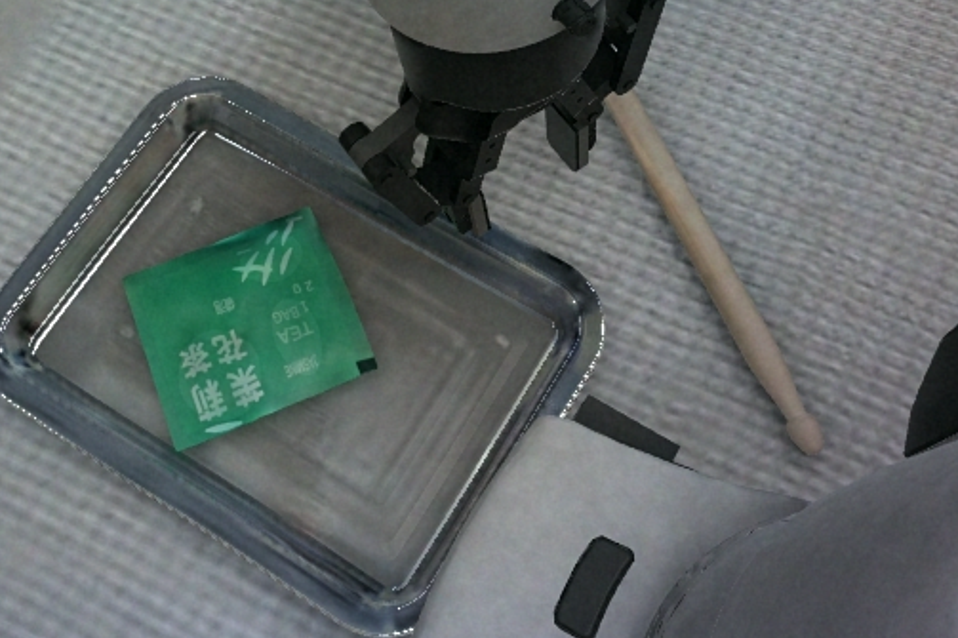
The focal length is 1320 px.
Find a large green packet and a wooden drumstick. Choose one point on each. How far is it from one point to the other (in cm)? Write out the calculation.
Large green packet: pixel (282, 305), depth ≈ 62.5 cm
Wooden drumstick: pixel (720, 273), depth ≈ 60.3 cm
Difference in the image plane ≈ 20.3 cm
Depth difference = 62.5 − 60.3 = 2.2 cm
Distance = √(difference in the image plane² + depth difference²) = √(20.3² + 2.2²) = 20.4 cm
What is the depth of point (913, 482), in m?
0.175
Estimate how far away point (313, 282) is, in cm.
62.9
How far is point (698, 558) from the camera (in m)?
0.273
